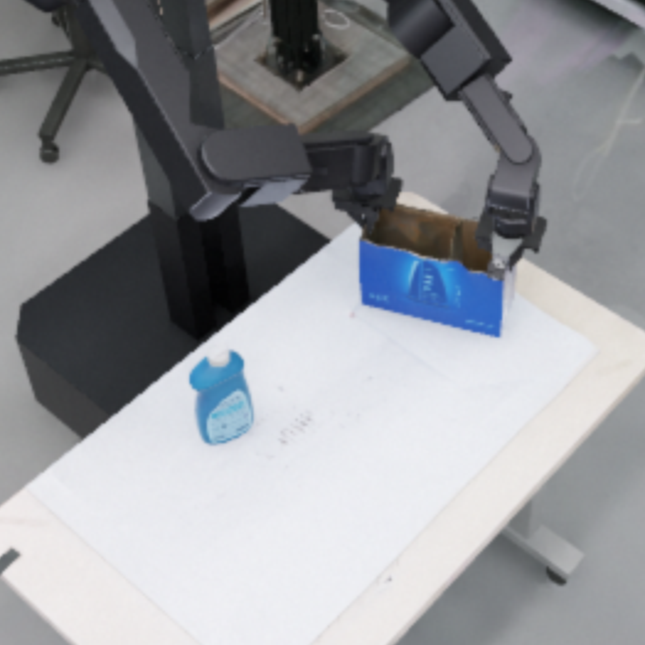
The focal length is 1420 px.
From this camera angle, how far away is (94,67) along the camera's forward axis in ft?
12.141

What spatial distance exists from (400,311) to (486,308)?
0.160m

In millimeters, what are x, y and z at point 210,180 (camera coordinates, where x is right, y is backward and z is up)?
(-150, -1932, 191)

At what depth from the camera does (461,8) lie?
2.114m

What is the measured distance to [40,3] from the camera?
10.702 feet

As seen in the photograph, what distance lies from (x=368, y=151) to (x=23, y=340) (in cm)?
109.3

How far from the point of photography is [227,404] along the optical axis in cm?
218.1

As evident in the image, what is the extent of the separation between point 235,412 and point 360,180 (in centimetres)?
40.1

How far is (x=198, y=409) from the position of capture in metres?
2.190

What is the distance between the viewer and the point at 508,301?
2.333 m

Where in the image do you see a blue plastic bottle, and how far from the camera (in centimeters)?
(215, 419), 219.6 centimeters

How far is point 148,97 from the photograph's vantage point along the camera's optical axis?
6.359ft

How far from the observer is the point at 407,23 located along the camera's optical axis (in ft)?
7.011

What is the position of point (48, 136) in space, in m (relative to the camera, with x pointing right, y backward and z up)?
(-0.671, -3.564, 0.459)
